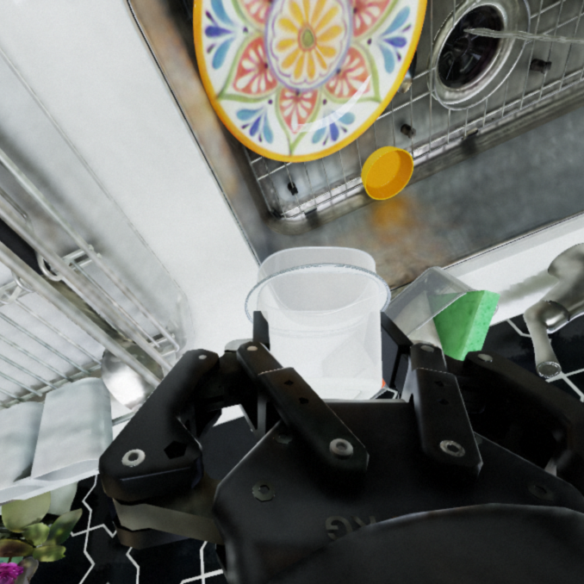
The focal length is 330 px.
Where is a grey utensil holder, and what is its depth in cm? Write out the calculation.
Pixel: (21, 459)
Edges: (19, 403), (50, 490)
Size in pixels = √((50 − 19)² + (490 − 403)²) = 92 px
Actual size ≈ 10.2 cm
Depth = focal length × actual size / size in pixels = 330 × 10.2 / 92 = 36.6 cm
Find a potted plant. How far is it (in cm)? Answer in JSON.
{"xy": [47, 524], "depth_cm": 45.1}
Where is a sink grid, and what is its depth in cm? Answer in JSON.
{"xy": [411, 133], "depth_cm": 48.4}
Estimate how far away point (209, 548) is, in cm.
46.4
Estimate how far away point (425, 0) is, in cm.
36.5
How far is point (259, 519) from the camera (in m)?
0.066
